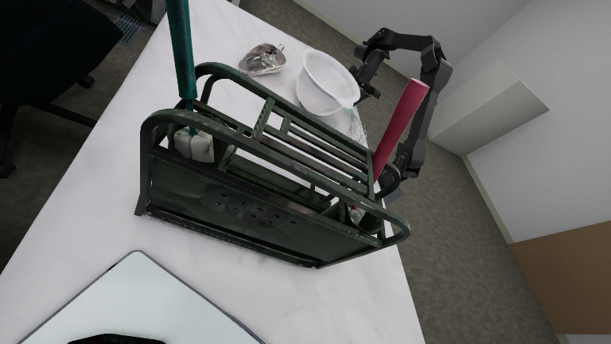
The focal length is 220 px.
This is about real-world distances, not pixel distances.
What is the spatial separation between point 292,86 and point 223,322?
0.68 meters

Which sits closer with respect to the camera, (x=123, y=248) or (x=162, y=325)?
(x=162, y=325)

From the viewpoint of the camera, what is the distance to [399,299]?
54.2 centimetres

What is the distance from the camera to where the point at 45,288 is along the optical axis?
0.884 ft

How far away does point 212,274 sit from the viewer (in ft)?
1.20

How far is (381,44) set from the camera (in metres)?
0.77

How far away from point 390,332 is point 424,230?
1760 millimetres

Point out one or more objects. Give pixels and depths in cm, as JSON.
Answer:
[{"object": "red handled utensil", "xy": [400, 116], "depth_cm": 25.9}, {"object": "silver metal scoop", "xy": [251, 62], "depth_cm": 71.3}, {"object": "dark green dish rack", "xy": [273, 220], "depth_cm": 33.4}, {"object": "teal handled utensil", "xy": [180, 53], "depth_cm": 21.9}, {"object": "white mixing bowl", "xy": [328, 80], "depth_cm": 78.1}]

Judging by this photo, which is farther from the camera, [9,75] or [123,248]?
[9,75]

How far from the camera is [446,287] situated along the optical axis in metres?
1.76

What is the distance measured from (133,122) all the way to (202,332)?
15.20 inches

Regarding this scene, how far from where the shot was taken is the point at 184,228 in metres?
0.38

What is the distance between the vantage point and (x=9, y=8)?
66.3 centimetres

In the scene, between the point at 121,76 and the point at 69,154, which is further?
the point at 121,76

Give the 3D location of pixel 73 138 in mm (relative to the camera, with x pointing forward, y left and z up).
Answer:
(971, 1010, 147)

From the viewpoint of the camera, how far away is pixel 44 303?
0.863 feet

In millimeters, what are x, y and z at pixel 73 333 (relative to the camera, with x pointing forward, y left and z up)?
(260, 271, -188)

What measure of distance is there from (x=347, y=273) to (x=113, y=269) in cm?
41.9
